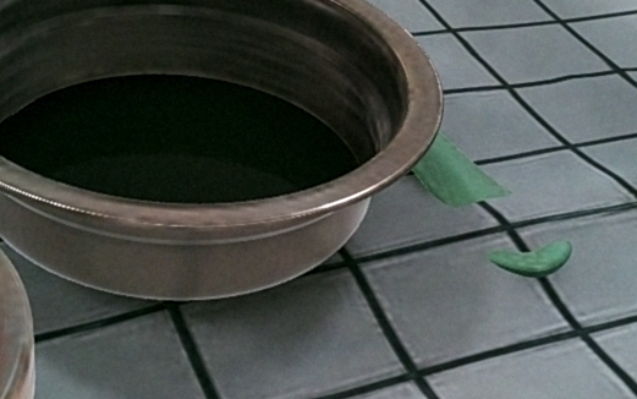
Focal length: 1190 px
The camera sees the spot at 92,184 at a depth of 30.9cm.
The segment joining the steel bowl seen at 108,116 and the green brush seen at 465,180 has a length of 10.3cm.
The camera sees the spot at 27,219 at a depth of 27.2cm.
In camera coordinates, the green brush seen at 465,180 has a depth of 34.1cm.
